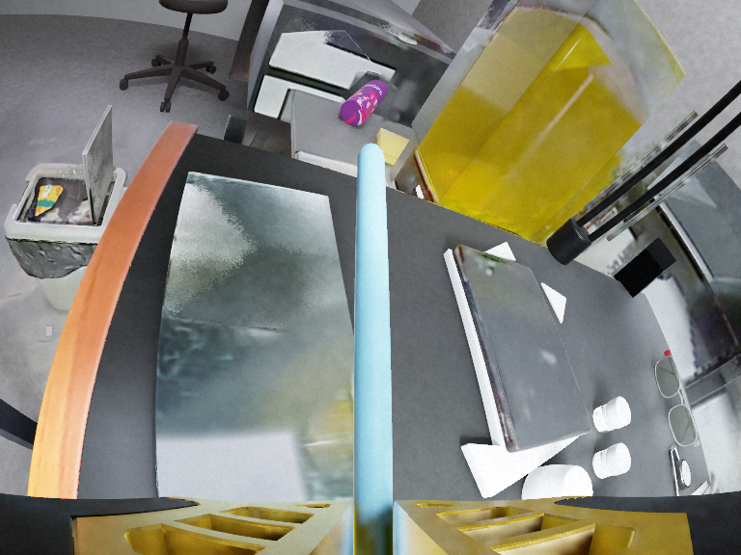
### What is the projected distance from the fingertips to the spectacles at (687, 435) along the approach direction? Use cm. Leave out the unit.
22.1

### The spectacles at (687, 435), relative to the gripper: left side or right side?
right

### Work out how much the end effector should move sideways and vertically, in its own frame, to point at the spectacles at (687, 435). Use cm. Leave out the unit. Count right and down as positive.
37.0, 10.5

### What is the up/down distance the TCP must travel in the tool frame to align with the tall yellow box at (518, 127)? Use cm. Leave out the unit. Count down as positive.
-23.9

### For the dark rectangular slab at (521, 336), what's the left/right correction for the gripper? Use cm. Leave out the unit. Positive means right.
10.1

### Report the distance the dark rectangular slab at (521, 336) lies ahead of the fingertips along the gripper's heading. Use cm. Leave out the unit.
15.7

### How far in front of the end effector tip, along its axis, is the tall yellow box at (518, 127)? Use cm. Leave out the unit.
23.1

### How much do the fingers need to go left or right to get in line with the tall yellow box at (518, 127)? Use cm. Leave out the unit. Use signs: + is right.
15.3

